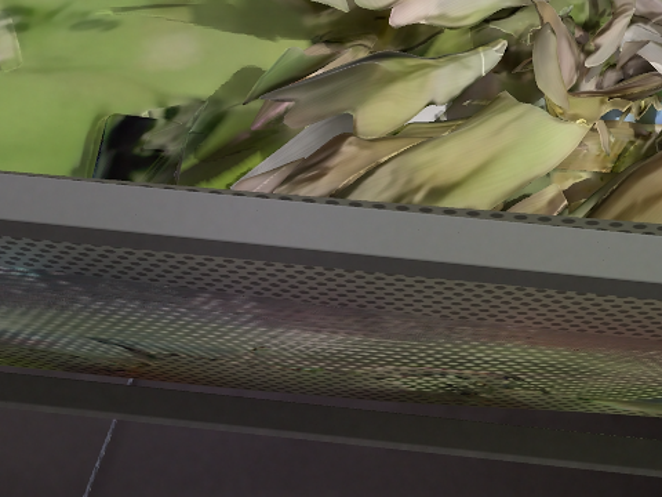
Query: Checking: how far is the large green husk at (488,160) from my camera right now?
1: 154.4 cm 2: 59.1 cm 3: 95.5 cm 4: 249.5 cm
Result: 3
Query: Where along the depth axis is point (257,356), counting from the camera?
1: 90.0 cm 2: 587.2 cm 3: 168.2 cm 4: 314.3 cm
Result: 1
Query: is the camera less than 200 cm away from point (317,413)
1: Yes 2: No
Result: 1
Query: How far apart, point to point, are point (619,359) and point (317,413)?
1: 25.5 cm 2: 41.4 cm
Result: 1
